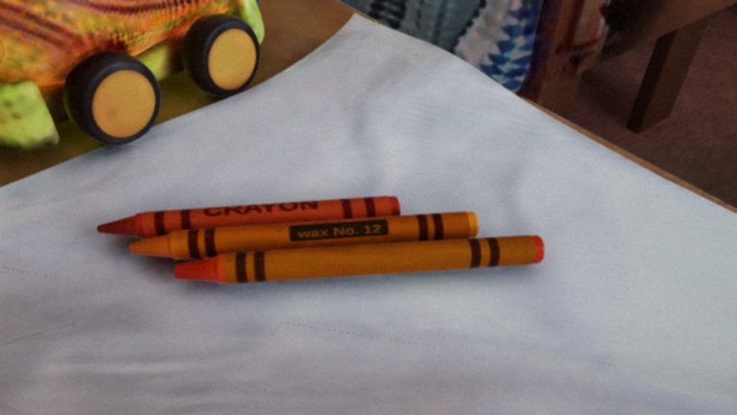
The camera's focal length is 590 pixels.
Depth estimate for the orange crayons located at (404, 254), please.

Depth: 0.138 meters.

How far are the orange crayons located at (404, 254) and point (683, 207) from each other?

My estimate is 0.088 meters.

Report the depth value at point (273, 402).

Its depth is about 0.093 meters.

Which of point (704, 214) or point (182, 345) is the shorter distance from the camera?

point (182, 345)

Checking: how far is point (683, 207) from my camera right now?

That's 0.168 meters.

